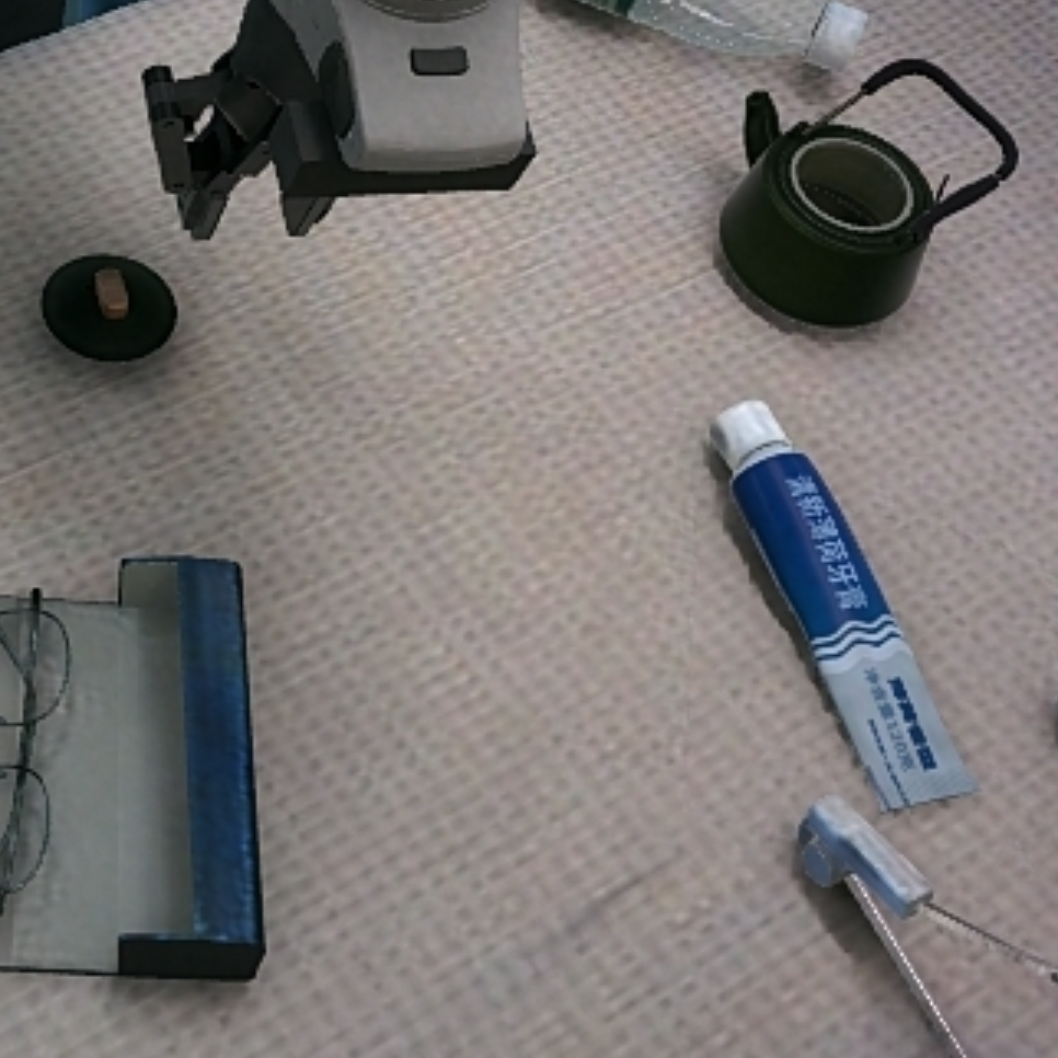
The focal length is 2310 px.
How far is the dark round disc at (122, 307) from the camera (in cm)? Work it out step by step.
True span ≈ 6.1 cm
Edges: (39, 307), (176, 307)
Apparent span = 176 - 39 = 137 px
Depth = focal length · true span / apparent span = 2310 · 6.1 / 137 = 102.9 cm
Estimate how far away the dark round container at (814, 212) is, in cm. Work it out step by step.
True span ≈ 14.3 cm
Edges: (748, 292), (938, 65)
Apparent span = √((938 - 748)² + (292 - 65)²) = 296 px
Depth = focal length · true span / apparent span = 2310 · 14.3 / 296 = 111.6 cm
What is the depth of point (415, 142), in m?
0.79
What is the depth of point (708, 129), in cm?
117.5
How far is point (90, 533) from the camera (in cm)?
97.2
